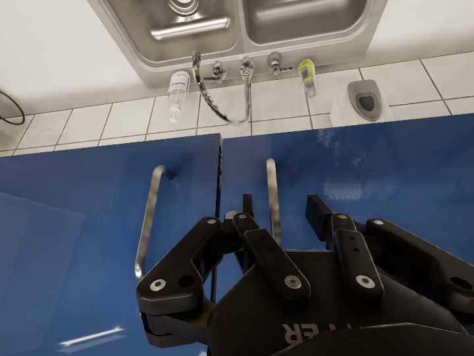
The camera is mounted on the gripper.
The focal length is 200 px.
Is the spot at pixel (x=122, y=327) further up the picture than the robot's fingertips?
no
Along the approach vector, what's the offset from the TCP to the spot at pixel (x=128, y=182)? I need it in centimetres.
5.9
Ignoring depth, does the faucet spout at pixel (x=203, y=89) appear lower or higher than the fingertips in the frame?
higher
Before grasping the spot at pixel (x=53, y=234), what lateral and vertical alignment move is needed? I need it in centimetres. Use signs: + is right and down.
(-22.9, 4.9)
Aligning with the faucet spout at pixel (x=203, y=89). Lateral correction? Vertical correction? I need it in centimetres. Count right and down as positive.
(-12.3, -12.0)
